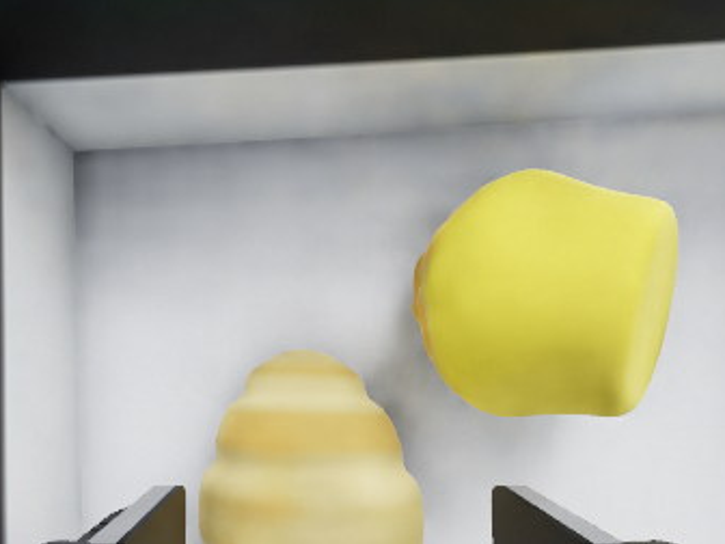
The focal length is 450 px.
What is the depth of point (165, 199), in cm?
15.9
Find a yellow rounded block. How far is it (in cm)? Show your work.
Pixel: (512, 329)
Opposite edges: (517, 416), (565, 175)
Size in pixels = sqrt((565 - 517)^2 + (416 - 175)^2) = 246 px
True size ≈ 6.0 cm
Distance = focal length * true size / size in pixels = 450 * 6.0 / 246 = 11.0 cm
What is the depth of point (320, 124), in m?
0.153
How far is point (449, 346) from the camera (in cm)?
11.1
